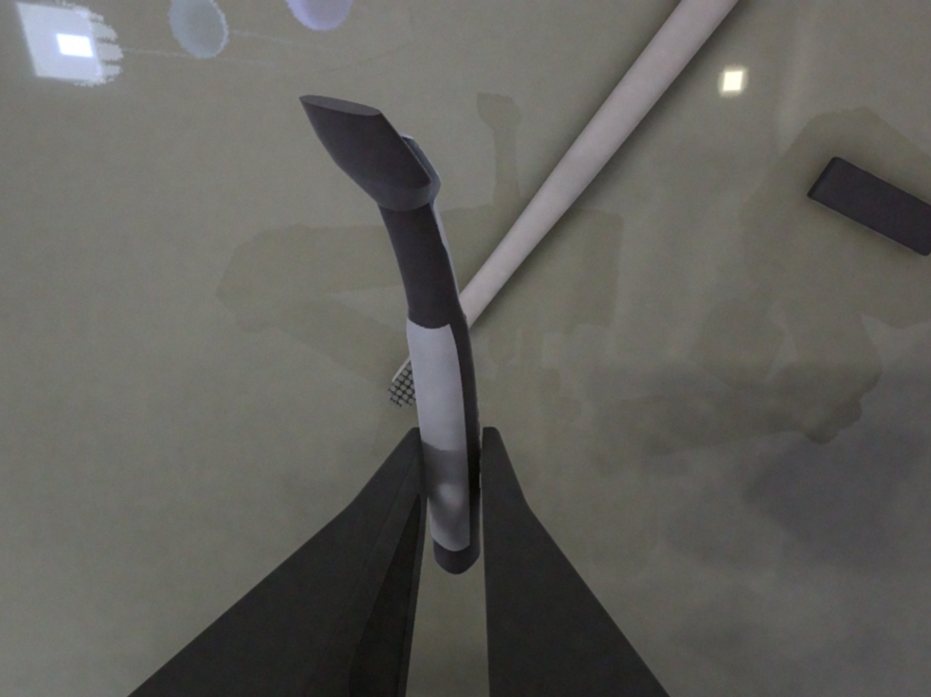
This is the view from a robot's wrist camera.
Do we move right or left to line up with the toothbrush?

Right

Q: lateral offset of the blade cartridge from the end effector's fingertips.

Right 12.2 cm

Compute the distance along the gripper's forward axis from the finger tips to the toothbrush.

5.9 cm

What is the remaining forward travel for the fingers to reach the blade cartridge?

5.1 cm

